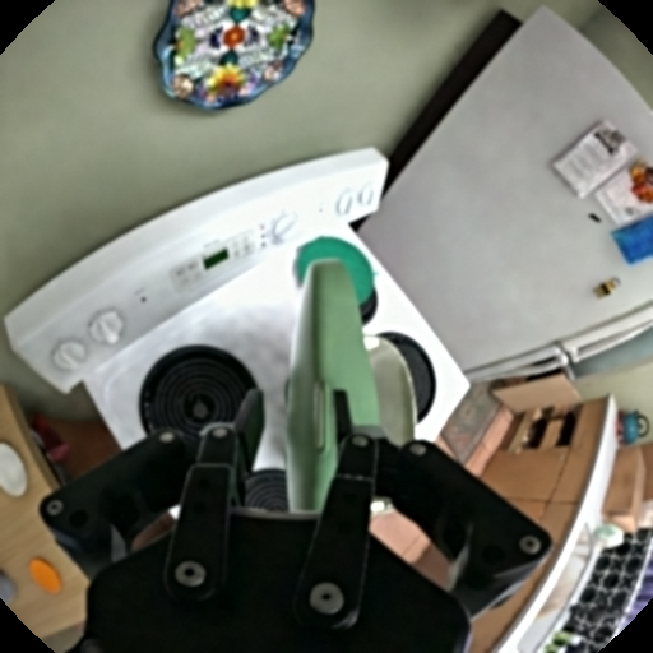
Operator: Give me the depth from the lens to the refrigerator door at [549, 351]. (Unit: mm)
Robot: The refrigerator door at [549, 351] sits about 707 millimetres away.
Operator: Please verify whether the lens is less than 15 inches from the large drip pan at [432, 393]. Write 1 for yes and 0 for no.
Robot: 0
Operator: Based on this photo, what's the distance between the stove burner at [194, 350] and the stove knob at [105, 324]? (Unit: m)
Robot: 0.232 metres or so.
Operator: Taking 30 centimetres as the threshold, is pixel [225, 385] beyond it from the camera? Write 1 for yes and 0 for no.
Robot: 1
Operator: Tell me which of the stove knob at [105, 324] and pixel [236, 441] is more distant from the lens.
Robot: The stove knob at [105, 324] is the farther one.
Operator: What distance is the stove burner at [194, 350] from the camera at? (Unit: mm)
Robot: Roughly 539 millimetres from the viewpoint.
